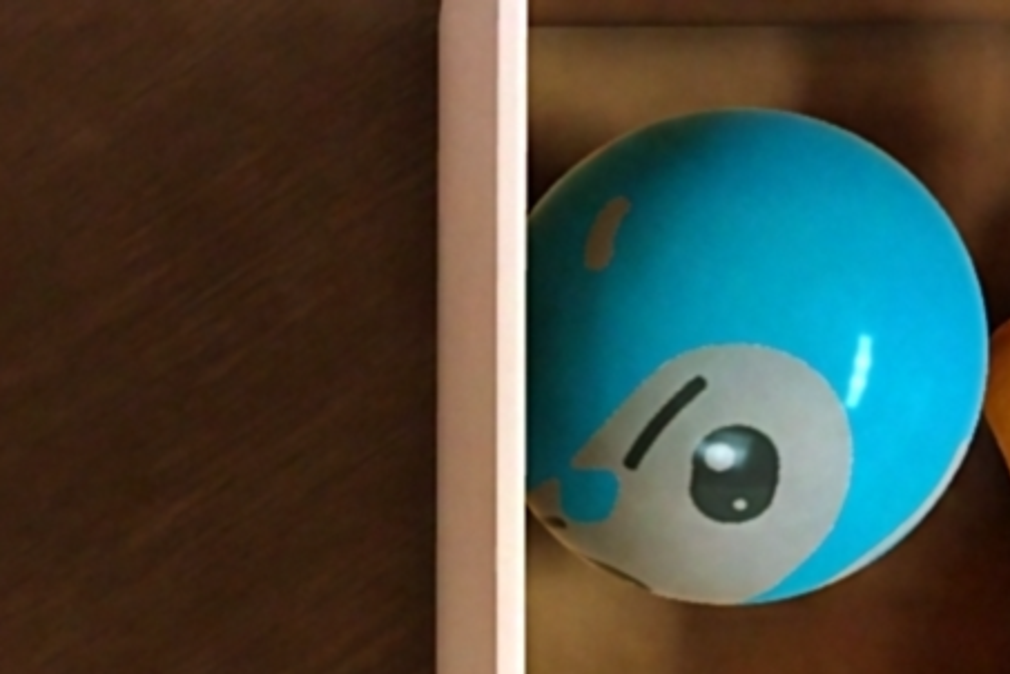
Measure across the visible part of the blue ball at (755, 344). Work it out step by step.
Real size ≈ 5.6 cm
Opposite edges: (755, 107), (755, 602)
Size in the image = 602 − 107 = 495 px
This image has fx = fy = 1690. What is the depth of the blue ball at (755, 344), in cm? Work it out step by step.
Distance = focal length × real size / size in the image = 1690 × 5.6 / 495 = 19.1 cm
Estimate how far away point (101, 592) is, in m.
0.24
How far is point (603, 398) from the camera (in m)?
0.18
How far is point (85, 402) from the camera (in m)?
0.24
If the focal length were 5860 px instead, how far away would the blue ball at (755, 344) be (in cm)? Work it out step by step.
Distance = focal length × real size / size in the image = 5860 × 5.6 / 495 = 66.3 cm
